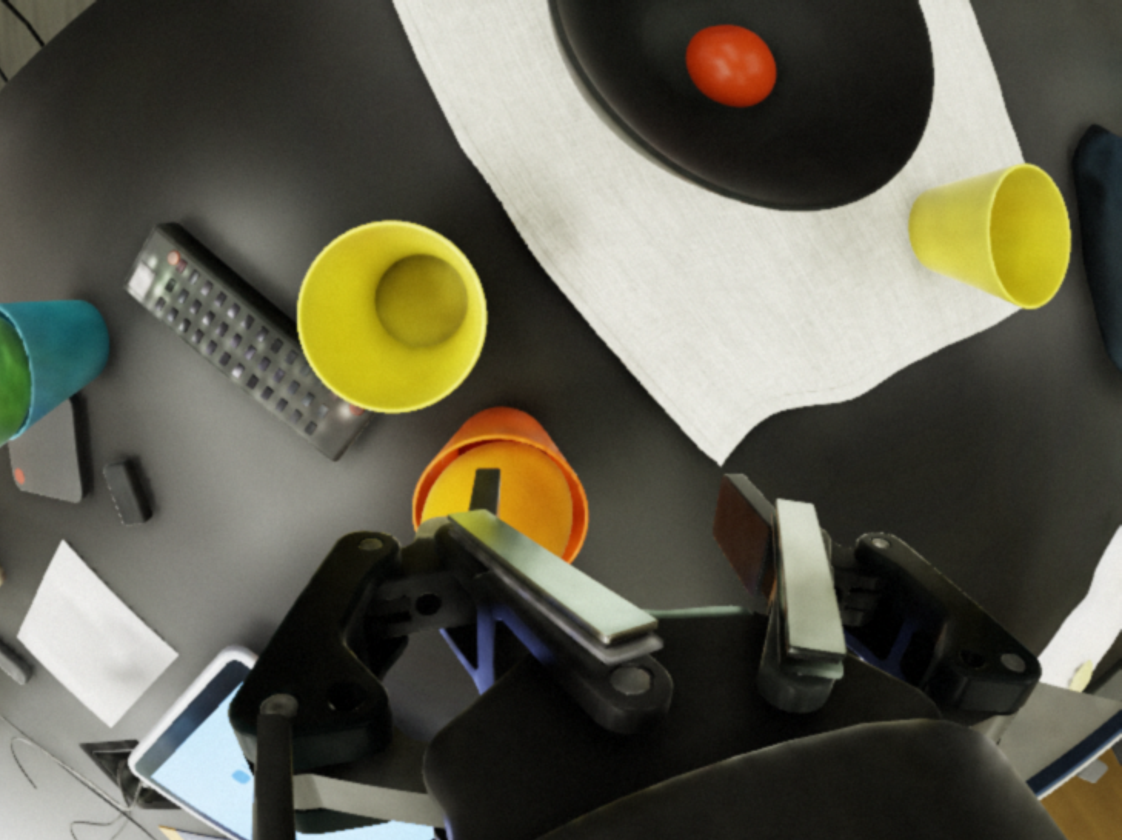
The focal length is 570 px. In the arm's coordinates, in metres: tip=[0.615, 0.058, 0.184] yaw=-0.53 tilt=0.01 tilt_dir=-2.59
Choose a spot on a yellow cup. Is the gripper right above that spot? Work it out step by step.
Yellow cup: at (1016, 254)
Spot straight below the gripper: (569, 379)
Offset right in the image ~ 0.263 m
Offset up in the image ~ 0.110 m
Image right, in the arm's axes = (cos(yaw), sin(yaw)) = (cos(-0.53), sin(-0.53)) = (0.863, -0.506)
Image up, in the arm's axes = (-sin(yaw), cos(yaw)) = (0.506, 0.863)
Move = offset right * image right + offset up * image up = 0.263 * (0.863, -0.506) + 0.110 * (0.506, 0.863) = (0.283, -0.038) m
Goal = tip + move = (0.615, 0.058) + (0.283, -0.038) = (0.898, 0.020) m
Length of the move = sqrt(0.283**2 + (-0.038)**2) = 0.286 m
Lined up (within 0.02 m)? 0.286 >= 0.02, so no
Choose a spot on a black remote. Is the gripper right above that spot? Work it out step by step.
Black remote: at (185, 271)
Spot straight below the gripper: (569, 379)
Offset right in the image ~ -0.213 m
Offset up in the image ~ 0.063 m
Image right, in the arm's axes = (cos(yaw), sin(yaw)) = (cos(-0.53), sin(-0.53)) = (0.863, -0.506)
Image up, in the arm's axes = (-sin(yaw), cos(yaw)) = (0.506, 0.863)
Move = offset right * image right + offset up * image up = -0.213 * (0.863, -0.506) + 0.063 * (0.506, 0.863) = (-0.152, 0.162) m
Goal = tip + move = (0.615, 0.058) + (-0.152, 0.162) = (0.463, 0.220) m
Length of the move = sqrt((-0.152)**2 + 0.162**2) = 0.222 m
Lined up (within 0.02 m)? 0.222 >= 0.02, so no
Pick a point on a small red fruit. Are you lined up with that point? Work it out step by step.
Small red fruit: at (724, 57)
Spot straight below the gripper: (569, 379)
Offset right in the image ~ 0.055 m
Offset up in the image ~ 0.167 m
Image right, in the arm's axes = (cos(yaw), sin(yaw)) = (cos(-0.53), sin(-0.53)) = (0.863, -0.506)
Image up, in the arm's axes = (-sin(yaw), cos(yaw)) = (0.506, 0.863)
Move = offset right * image right + offset up * image up = 0.055 * (0.863, -0.506) + 0.167 * (0.506, 0.863) = (0.132, 0.116) m
Goal = tip + move = (0.615, 0.058) + (0.132, 0.116) = (0.747, 0.174) m
Length of the move = sqrt(0.132**2 + 0.116**2) = 0.176 m
Lined up (within 0.02 m)? 0.176 >= 0.02, so no
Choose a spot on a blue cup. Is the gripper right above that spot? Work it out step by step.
Blue cup: at (59, 371)
Spot straight below the gripper: (569, 379)
Offset right in the image ~ -0.287 m
Offset up in the image ~ 0.017 m
Image right, in the arm's axes = (cos(yaw), sin(yaw)) = (cos(-0.53), sin(-0.53)) = (0.863, -0.506)
Image up, in the arm's axes = (-sin(yaw), cos(yaw)) = (0.506, 0.863)
Move = offset right * image right + offset up * image up = -0.287 * (0.863, -0.506) + 0.017 * (0.506, 0.863) = (-0.239, 0.160) m
Goal = tip + move = (0.615, 0.058) + (-0.239, 0.160) = (0.376, 0.218) m
Length of the move = sqrt((-0.239)**2 + 0.160**2) = 0.288 m
Lined up (within 0.02 m)? 0.288 >= 0.02, so no
